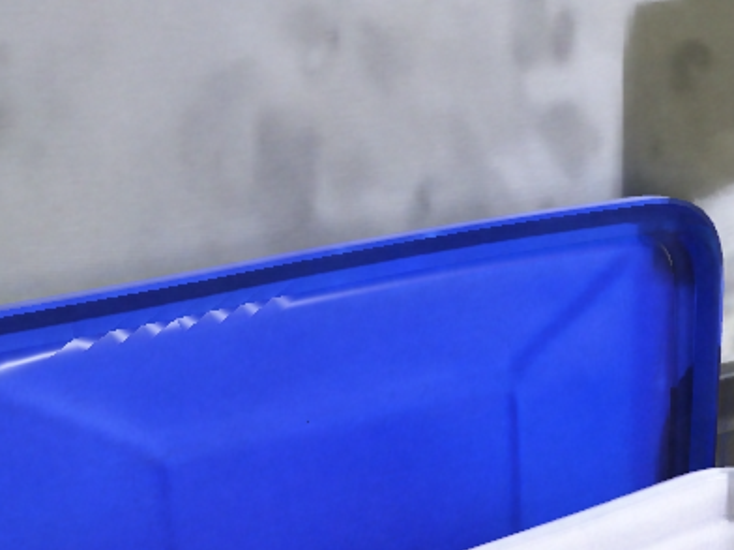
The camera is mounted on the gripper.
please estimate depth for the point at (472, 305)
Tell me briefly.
Close to 18.7 in.
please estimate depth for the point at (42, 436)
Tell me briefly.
Close to 16.2 in.
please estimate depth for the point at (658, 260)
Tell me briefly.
Close to 20.0 in.
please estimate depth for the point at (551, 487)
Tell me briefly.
Close to 20.1 in.
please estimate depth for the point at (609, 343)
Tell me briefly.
Close to 19.9 in.
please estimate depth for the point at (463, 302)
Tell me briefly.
Close to 18.6 in.
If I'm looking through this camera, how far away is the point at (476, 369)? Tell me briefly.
Looks like 19.0 in.
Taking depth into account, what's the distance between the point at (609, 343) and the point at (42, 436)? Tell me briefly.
approx 7.3 in
